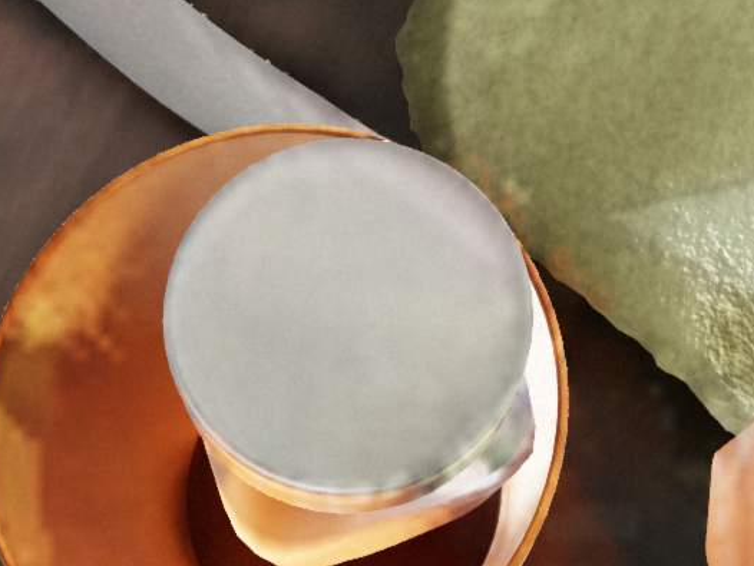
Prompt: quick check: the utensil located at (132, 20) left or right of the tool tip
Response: Should be left.

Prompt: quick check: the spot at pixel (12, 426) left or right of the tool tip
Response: Should be left.

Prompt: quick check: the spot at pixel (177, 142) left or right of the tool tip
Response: Should be left.

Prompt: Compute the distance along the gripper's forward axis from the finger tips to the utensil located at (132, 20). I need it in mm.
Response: I'd say 166 millimeters.

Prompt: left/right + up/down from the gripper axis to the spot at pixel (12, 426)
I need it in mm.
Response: It's 48 millimeters left and 22 millimeters down.

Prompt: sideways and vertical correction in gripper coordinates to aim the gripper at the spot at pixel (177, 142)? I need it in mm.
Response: You'd move 48 millimeters left and 21 millimeters down.

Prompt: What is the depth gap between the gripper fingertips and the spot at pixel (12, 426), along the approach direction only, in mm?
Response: 47 millimeters ahead.

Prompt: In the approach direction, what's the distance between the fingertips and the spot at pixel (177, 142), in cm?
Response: Approximately 15.3 centimeters.

